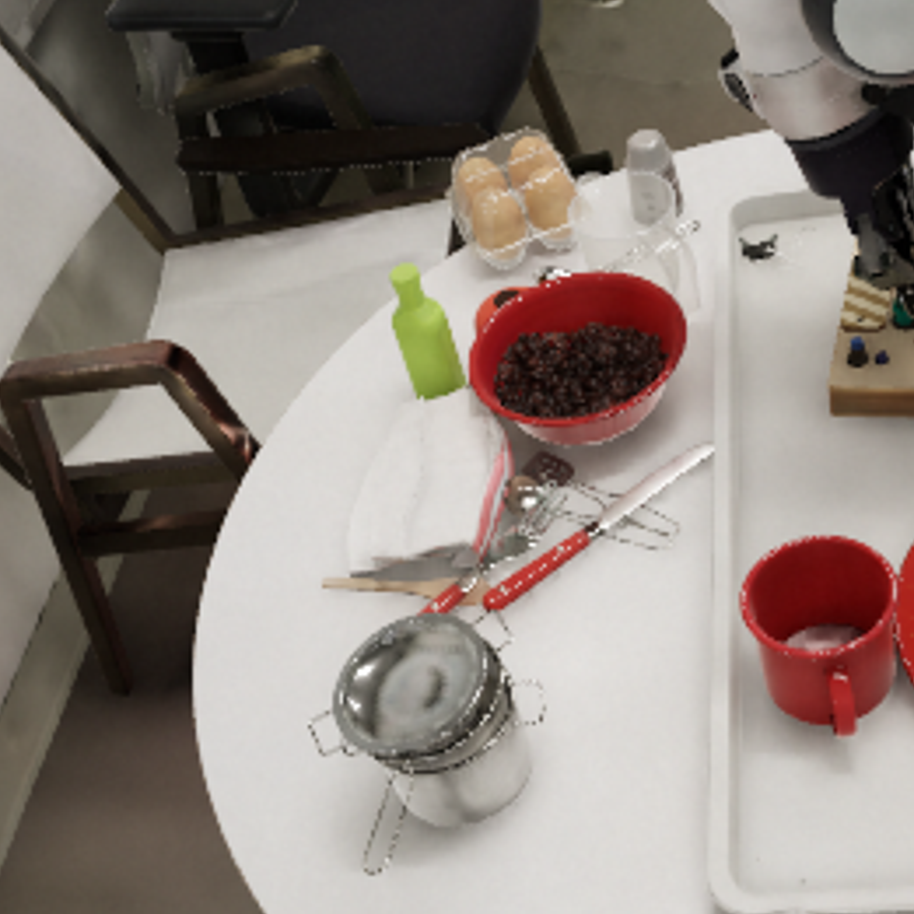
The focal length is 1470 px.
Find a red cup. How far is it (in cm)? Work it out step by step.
Location: (824, 597)
Edges: (819, 536), (819, 724)
Apparent size = 724 - 536 = 188 px
Real size ~ 11.3 cm
Distance from the camera = focal length * real size / apparent size = 1470 * 11.3 / 188 = 88.4 cm
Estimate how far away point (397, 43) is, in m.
2.023
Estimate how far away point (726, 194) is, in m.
1.234
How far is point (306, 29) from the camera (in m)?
2.094
